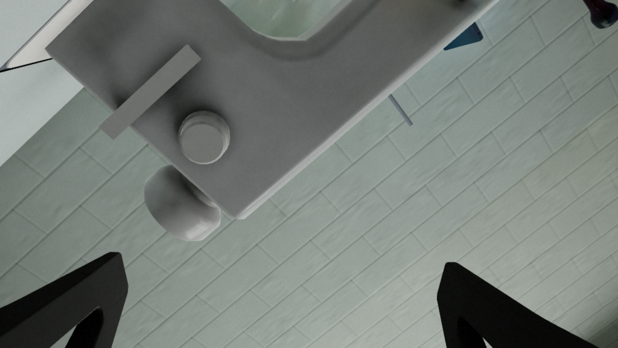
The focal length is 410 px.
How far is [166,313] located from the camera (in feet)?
2.822

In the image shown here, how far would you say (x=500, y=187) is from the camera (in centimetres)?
88.9

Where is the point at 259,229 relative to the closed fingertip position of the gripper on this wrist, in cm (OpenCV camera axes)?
(-9.2, 8.4, 71.0)

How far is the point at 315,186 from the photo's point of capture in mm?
812

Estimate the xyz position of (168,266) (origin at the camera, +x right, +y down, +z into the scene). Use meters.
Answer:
(-0.282, 0.184, 0.820)

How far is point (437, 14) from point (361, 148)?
1.501 feet

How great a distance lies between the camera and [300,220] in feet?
2.736

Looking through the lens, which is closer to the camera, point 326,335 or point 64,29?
point 64,29

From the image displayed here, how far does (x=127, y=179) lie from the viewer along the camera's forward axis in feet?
2.438

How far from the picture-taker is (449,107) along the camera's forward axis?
2.622ft

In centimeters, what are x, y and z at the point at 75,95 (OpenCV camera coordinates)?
(-38.6, -12.9, 67.7)

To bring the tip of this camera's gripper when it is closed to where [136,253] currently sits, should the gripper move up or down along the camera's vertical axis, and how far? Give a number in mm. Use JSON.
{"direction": "down", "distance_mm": 126}

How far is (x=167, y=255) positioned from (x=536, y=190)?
2.625ft

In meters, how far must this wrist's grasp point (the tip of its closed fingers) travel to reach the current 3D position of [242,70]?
0.251

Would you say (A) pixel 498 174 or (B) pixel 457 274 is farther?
(A) pixel 498 174

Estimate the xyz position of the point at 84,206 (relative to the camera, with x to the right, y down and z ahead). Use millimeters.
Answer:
(-409, 60, 748)

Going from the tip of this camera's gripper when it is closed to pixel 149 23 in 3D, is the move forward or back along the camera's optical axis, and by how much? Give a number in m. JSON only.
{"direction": "forward", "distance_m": 0.192}

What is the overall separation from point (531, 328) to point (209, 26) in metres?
0.307

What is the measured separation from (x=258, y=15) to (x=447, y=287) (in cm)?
65.0

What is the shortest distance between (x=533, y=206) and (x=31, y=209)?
3.348 feet

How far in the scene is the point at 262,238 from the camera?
835mm

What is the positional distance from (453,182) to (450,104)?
0.555 ft

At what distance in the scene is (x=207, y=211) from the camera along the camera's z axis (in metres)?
0.393

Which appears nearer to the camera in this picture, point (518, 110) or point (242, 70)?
point (242, 70)

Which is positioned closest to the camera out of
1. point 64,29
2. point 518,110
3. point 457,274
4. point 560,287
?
point 457,274

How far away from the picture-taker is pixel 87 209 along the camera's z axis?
2.461ft

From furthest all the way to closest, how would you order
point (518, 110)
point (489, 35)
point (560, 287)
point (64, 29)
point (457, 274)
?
point (560, 287)
point (518, 110)
point (489, 35)
point (64, 29)
point (457, 274)
